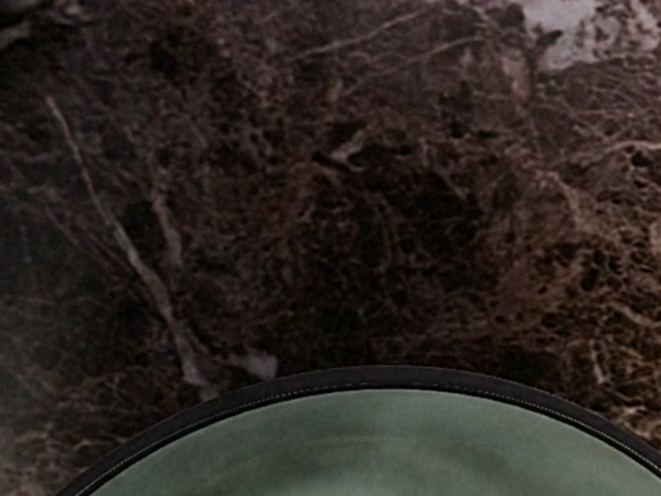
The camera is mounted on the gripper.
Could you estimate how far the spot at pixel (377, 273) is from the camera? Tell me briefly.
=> Looks like 132 mm.
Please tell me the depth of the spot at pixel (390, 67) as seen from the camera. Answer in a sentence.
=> I'd estimate 132 mm.
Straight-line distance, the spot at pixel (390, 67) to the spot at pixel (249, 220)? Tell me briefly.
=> About 49 mm.
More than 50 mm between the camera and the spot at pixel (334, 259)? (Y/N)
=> Y
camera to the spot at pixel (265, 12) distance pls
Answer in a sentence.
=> I'd say 132 mm.
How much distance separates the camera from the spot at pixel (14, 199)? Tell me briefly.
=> Maybe 131 mm.
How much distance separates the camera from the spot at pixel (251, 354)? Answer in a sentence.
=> The spot at pixel (251, 354) sits about 131 mm away.
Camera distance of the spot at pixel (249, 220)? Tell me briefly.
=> Around 131 mm.
